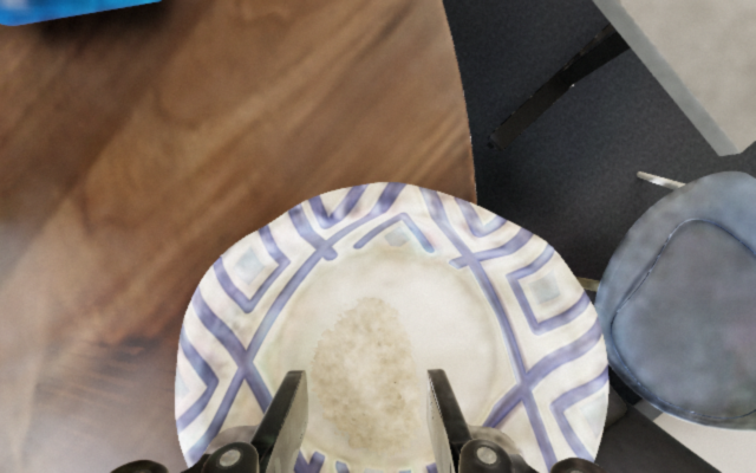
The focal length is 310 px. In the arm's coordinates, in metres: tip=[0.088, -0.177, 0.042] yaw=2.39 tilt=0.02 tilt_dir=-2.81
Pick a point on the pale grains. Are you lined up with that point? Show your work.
Pale grains: pixel (371, 399)
Where the gripper would land: (368, 371)
Gap right in the image ~ 0.001 m
Gap up in the image ~ -0.013 m
Image right, in the arm's axes = (cos(yaw), sin(yaw)) = (cos(2.39), sin(2.39)) = (-0.731, 0.683)
Image up, in the arm's axes = (-sin(yaw), cos(yaw)) = (-0.683, -0.731)
Move = gap right * image right + gap up * image up = 0.001 * (-0.731, 0.683) + (-0.013) * (-0.683, -0.731) = (0.008, 0.010) m
New position = tip + move = (0.088, -0.177) + (0.008, 0.010) = (0.096, -0.167) m
Distance to move = sqrt(0.008**2 + 0.010**2) = 0.013 m
Lined up (within 0.02 m)? 0.013 < 0.02, so yes
